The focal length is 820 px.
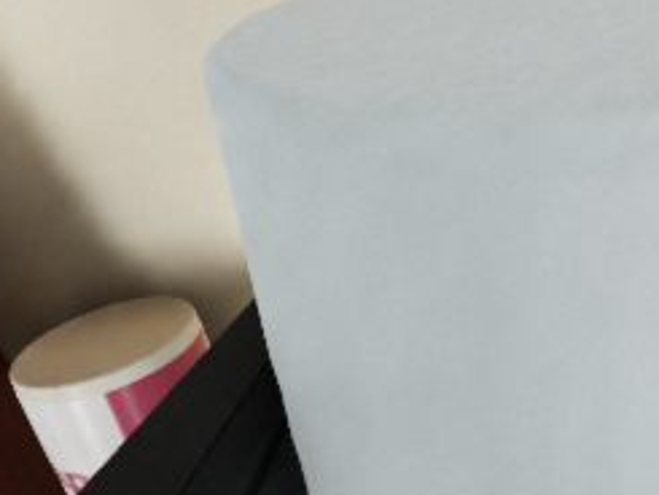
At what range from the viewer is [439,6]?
5.2 centimetres

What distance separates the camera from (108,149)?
0.721 feet

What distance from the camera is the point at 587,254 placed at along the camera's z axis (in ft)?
0.107

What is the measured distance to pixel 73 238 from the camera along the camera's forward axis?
23.5 centimetres

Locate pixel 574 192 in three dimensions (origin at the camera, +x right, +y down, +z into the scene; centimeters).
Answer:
(1.0, -0.2, 3.2)

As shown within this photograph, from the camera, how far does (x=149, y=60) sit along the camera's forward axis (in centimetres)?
20.6

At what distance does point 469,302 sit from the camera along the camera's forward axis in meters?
0.036

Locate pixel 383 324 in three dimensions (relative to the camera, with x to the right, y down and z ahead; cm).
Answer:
(0.3, 0.4, 3.9)

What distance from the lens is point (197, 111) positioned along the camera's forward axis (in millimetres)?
208

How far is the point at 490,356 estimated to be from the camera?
37mm

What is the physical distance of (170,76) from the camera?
20.6cm
